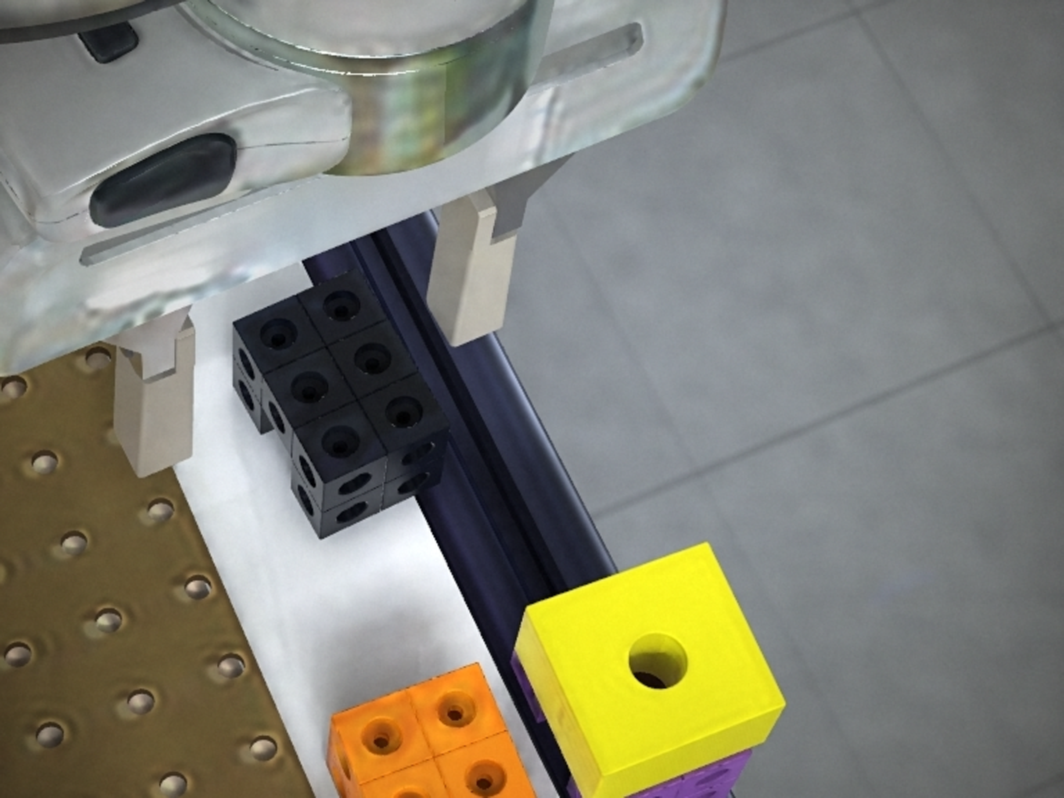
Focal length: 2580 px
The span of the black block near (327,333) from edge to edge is 4.3cm.
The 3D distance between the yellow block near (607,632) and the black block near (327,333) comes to 12.3cm.
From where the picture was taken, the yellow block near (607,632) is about 66.3cm away.
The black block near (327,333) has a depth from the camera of 71.9cm.
